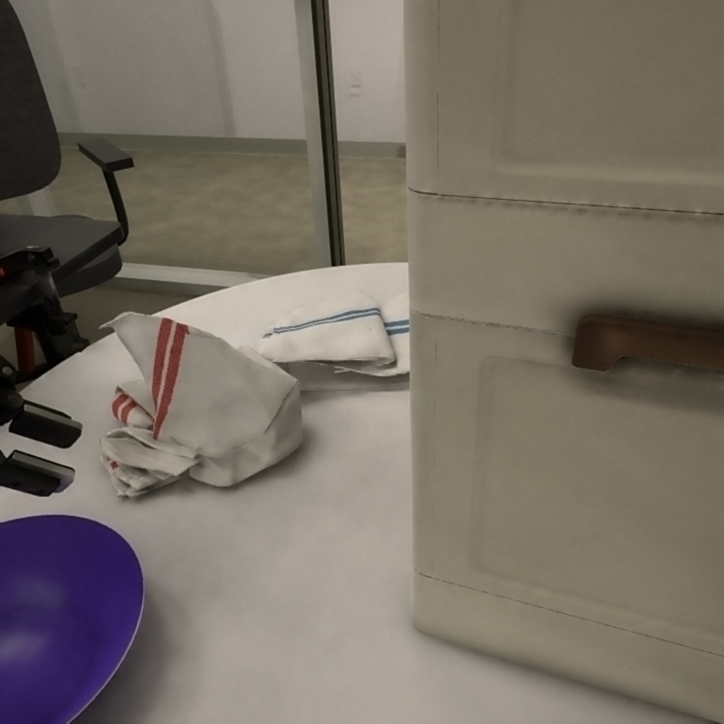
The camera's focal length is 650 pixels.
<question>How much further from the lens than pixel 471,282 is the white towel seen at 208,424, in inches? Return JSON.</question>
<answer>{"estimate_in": 11.4}</answer>
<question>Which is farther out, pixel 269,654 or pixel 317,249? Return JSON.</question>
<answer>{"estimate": "pixel 317,249"}</answer>
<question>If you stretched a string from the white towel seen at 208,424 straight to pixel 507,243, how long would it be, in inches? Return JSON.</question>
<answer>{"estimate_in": 15.2}</answer>
